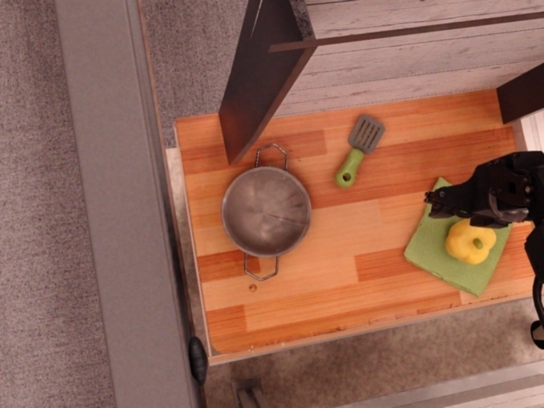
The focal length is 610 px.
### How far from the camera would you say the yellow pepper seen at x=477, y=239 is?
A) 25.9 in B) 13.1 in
A

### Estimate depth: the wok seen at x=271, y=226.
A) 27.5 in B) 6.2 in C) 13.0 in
A

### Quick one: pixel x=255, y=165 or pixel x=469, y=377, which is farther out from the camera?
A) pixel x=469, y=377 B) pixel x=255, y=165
A

